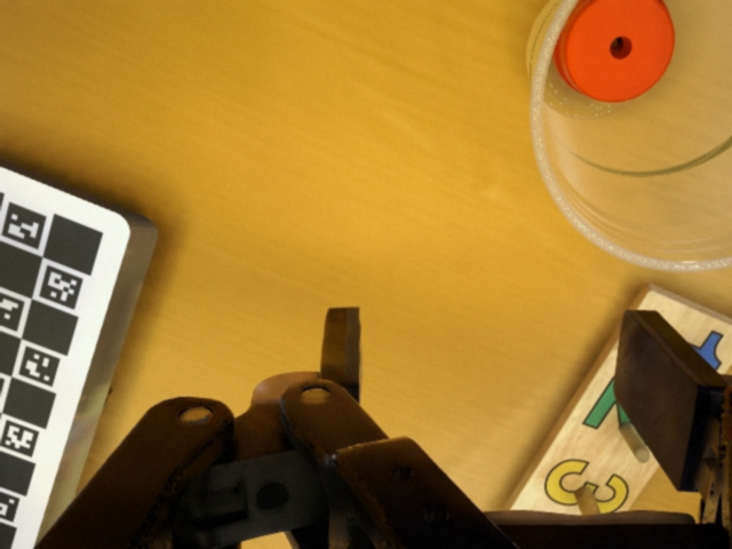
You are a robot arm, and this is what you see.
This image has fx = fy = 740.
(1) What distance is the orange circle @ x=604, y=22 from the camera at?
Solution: 25.3 centimetres
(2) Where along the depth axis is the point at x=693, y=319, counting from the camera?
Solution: 32.0 centimetres
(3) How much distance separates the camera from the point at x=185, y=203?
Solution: 31.0 centimetres
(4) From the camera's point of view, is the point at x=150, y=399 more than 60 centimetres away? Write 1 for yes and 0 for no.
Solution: 0
